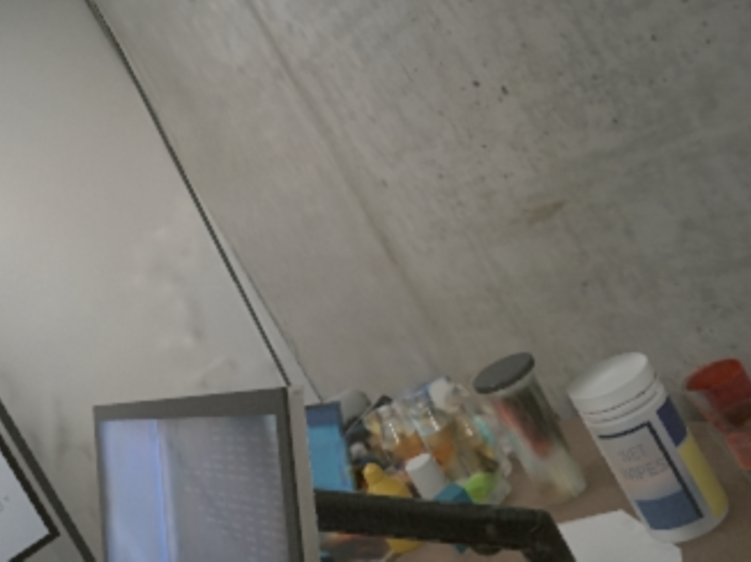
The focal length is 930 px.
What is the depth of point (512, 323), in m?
1.672
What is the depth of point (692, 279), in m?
1.259
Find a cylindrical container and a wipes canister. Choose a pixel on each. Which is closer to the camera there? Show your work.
Cylindrical container: pixel (554, 468), depth: about 135.7 cm
Wipes canister: pixel (643, 461), depth: about 111.9 cm
Compare the depths: 111.9 < 135.7
Closer to the camera: wipes canister
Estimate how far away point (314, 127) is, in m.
1.944
